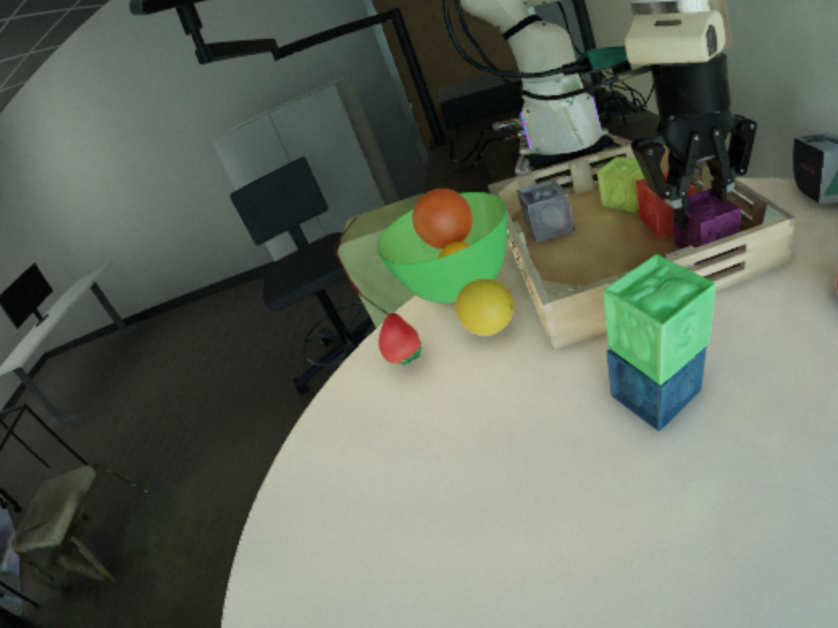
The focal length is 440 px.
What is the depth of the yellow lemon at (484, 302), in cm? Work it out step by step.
Actual size ≈ 5.6 cm
Edge pixels: (484, 277), (484, 335)
Size in the image = 335 − 277 = 58 px
Distance from the camera = focal length × actual size / size in the image = 440 × 5.6 / 58 = 42.5 cm
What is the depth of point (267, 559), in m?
0.287
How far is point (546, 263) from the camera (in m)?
0.502
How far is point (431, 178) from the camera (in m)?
0.996
